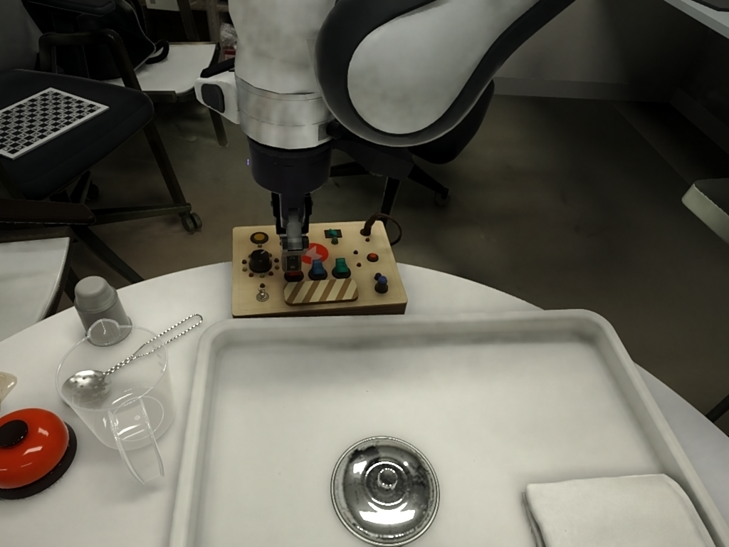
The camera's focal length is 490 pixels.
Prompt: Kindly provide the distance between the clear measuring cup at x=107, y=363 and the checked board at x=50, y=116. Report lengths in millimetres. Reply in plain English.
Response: The distance from the clear measuring cup at x=107, y=363 to the checked board at x=50, y=116 is 1052 mm.

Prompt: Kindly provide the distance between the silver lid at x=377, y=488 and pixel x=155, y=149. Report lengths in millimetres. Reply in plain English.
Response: The distance from the silver lid at x=377, y=488 to pixel x=155, y=149 is 1505 mm.

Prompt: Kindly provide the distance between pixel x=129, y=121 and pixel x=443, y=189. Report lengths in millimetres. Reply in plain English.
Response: The distance from pixel x=129, y=121 to pixel x=443, y=189 is 1109 mm.

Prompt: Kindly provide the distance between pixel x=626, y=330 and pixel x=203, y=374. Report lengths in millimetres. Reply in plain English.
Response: The distance from pixel x=626, y=330 to pixel x=203, y=374 is 1515 mm.

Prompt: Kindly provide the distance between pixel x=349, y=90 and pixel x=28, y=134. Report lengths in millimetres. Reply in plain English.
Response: The distance from pixel x=349, y=90 to pixel x=28, y=134 is 1187 mm.

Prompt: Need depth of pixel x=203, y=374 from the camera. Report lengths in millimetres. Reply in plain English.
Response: From the look of it, pixel x=203, y=374 is 464 mm from the camera.

